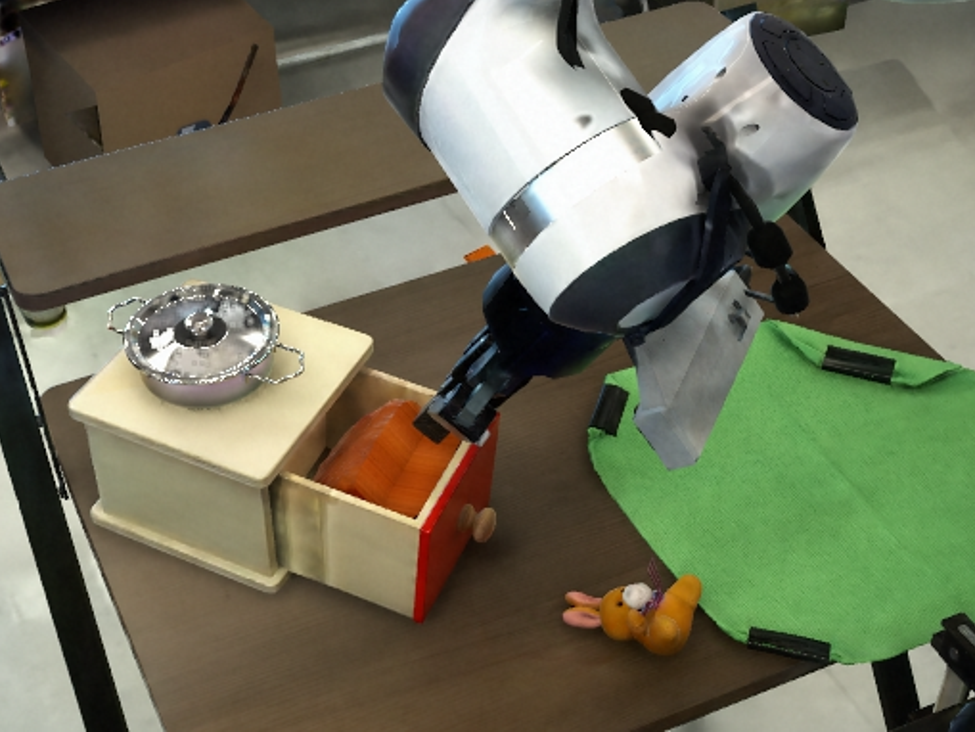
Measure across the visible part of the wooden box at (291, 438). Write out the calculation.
Actual size ≈ 18.1 cm
Opposite edges: (235, 580), (336, 325)
Apparent size = √((336 - 235)² + (580 - 325)²) = 274 px
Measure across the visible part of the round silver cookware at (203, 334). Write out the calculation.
Actual size ≈ 9.8 cm
Opposite edges: (124, 334), (275, 334)
Apparent size = 275 - 124 = 151 px
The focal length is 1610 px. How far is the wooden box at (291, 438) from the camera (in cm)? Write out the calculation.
Depth = focal length × actual size / apparent size = 1610 × 18.1 / 274 = 106.4 cm
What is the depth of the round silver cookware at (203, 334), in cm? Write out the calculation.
Depth = focal length × actual size / apparent size = 1610 × 9.8 / 151 = 104.5 cm
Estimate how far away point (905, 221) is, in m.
2.473
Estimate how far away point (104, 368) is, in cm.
106.3
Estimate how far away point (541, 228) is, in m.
0.705
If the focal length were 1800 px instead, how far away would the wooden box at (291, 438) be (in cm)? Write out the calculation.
Depth = focal length × actual size / apparent size = 1800 × 18.1 / 274 = 118.9 cm
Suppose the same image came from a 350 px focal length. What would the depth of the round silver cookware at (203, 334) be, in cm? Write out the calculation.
Depth = focal length × actual size / apparent size = 350 × 9.8 / 151 = 22.7 cm
